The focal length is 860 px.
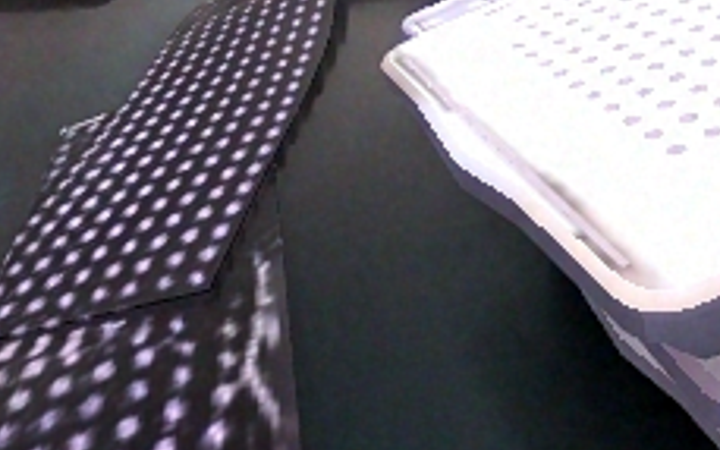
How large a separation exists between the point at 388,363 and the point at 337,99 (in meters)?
0.18

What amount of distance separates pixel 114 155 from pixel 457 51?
257 millimetres

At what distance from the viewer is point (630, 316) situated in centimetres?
10.3

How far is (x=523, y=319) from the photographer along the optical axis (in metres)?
0.22

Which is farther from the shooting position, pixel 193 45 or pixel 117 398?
pixel 193 45

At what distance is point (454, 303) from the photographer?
23.8 cm

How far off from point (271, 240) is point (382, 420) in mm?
101

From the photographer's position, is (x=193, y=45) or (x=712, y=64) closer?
(x=712, y=64)

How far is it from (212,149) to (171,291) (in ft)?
0.33

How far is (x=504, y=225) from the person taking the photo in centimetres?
26.0

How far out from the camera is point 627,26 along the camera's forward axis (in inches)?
6.51

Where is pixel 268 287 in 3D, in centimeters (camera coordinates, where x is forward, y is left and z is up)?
(27.4, 2.7, -1.9)

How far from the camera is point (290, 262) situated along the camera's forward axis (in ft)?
0.94

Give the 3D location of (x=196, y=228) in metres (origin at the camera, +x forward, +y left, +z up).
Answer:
(0.315, 0.057, -0.001)

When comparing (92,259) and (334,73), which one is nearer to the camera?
(92,259)

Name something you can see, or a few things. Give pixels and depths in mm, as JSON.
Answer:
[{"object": "perforated sheets", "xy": [121, 256], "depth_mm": 318}]

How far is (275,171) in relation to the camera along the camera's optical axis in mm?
342

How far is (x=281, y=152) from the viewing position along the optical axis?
1.169 feet
